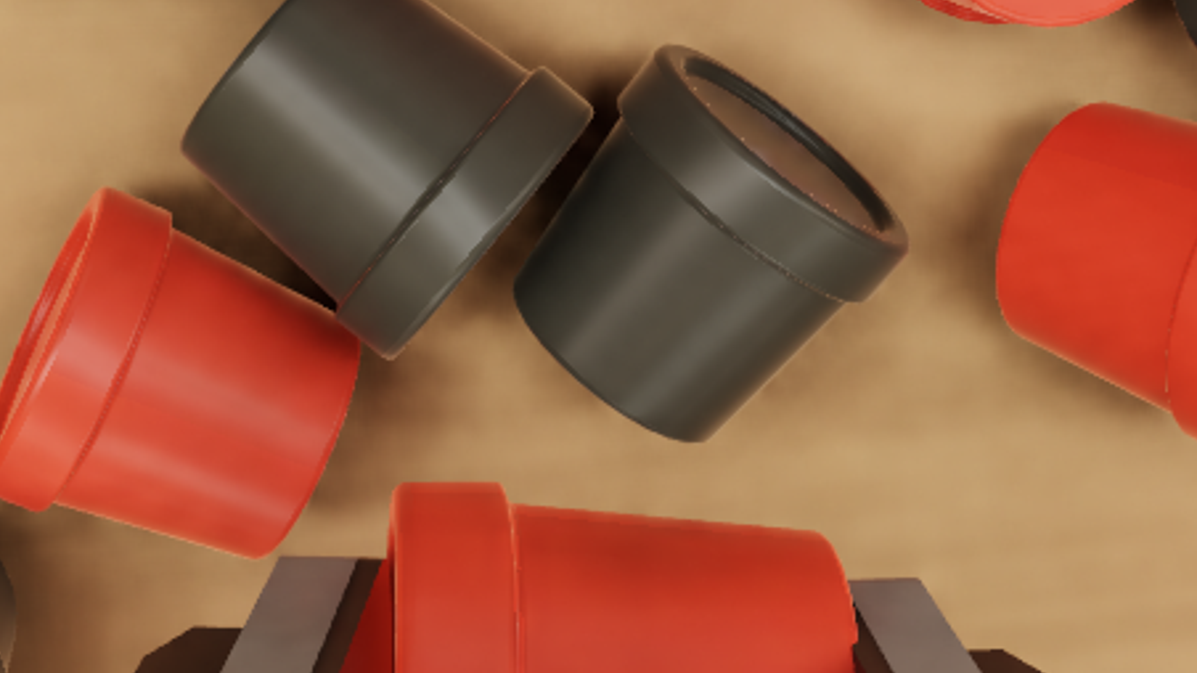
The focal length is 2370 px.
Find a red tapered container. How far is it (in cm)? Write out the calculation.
Location: (189, 435)
Opposite edges: (121, 521), (233, 259)
Size in pixels = √((233 - 121)² + (521 - 259)²) = 285 px
Actual size ≈ 2.6 cm
Depth = focal length · actual size / size in pixels = 2370 · 2.6 / 285 = 21.6 cm
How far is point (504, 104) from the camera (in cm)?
20.8
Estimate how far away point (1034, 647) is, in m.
0.252
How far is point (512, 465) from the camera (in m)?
0.242
